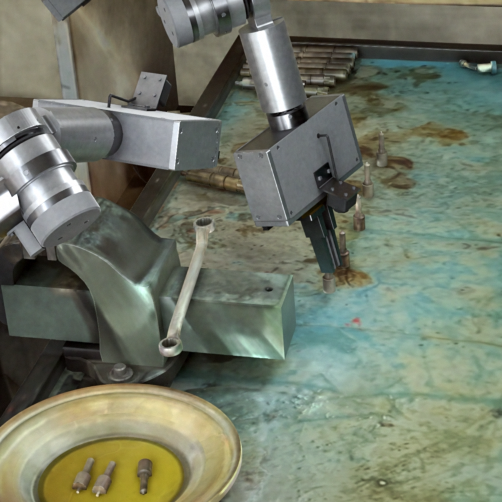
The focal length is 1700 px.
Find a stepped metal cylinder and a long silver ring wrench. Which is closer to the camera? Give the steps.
Stepped metal cylinder: pixel (366, 193), depth: about 202.2 cm
Long silver ring wrench: pixel (199, 250), depth: about 172.4 cm
Compare the depths: 172.4 < 202.2
Closer to the camera: long silver ring wrench
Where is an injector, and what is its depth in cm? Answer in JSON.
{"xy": [200, 175], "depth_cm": 207.4}
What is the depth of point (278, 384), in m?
1.709
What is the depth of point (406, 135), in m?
2.162
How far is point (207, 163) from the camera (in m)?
1.528
